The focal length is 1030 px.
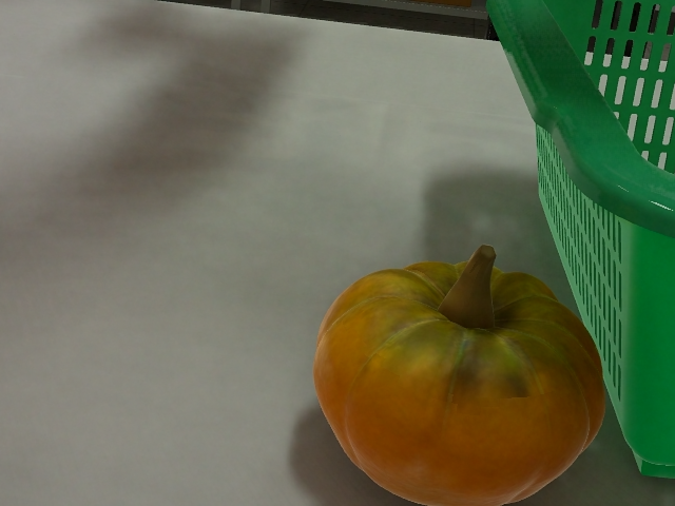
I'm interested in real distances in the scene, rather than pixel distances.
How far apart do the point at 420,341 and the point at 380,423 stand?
2.3 cm

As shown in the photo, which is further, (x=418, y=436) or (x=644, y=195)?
(x=418, y=436)

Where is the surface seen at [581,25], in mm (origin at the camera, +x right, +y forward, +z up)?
(104, 438, 97)

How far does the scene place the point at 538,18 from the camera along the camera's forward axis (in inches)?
13.81

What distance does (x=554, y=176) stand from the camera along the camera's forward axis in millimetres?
391

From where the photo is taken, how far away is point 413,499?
0.885 feet

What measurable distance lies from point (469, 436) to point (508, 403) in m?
0.013

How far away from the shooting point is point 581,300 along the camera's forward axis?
0.355 m

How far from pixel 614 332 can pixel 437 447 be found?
0.263 ft

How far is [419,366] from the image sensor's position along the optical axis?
0.253m

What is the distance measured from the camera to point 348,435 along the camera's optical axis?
0.878 ft

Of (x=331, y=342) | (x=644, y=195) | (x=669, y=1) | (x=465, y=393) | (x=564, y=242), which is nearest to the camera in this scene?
(x=644, y=195)

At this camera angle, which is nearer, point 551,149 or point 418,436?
point 418,436

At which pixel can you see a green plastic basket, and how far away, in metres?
(618, 248), 0.279 metres

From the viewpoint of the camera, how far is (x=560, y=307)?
0.280 meters

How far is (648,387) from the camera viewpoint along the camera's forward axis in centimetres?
28.0

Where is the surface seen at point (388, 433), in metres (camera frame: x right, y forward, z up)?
(0.013, 0.253, -0.045)

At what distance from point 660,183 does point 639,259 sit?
3.6 cm
